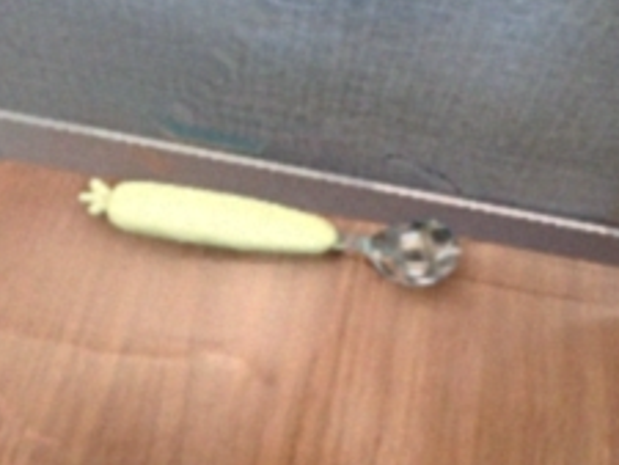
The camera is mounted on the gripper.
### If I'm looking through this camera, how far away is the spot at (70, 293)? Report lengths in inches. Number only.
9

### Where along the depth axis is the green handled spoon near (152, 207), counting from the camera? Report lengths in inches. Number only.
9

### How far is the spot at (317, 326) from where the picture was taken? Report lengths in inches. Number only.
9

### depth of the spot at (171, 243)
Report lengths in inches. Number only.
9

